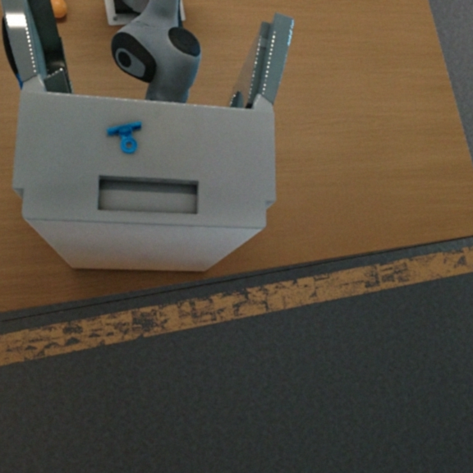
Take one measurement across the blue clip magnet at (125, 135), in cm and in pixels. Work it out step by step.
True size ≈ 4.2 cm
Opposite edges: (123, 125), (130, 153)
Size in pixels = √((130 - 123)² + (153 - 125)²) = 29 px
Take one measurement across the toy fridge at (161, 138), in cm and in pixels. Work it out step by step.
True size ≈ 37.8 cm
Opposite edges: (17, 131), (274, 145)
Size in pixels = √((274 - 17)² + (145 - 131)²) = 257 px
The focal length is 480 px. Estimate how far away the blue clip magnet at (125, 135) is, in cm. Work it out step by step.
Depth = focal length × true size / size in pixels = 480 × 4.2 / 29 = 69.5 cm
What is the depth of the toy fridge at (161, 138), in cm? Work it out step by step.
Depth = focal length × true size / size in pixels = 480 × 37.8 / 257 = 70.6 cm
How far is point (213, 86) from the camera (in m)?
1.376
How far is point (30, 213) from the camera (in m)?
0.664
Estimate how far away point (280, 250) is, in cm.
132.7
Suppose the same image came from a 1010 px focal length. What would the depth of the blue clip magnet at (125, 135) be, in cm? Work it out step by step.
Depth = focal length × true size / size in pixels = 1010 × 4.2 / 29 = 146.3 cm
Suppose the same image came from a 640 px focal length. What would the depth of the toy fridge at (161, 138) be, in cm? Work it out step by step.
Depth = focal length × true size / size in pixels = 640 × 37.8 / 257 = 94.1 cm
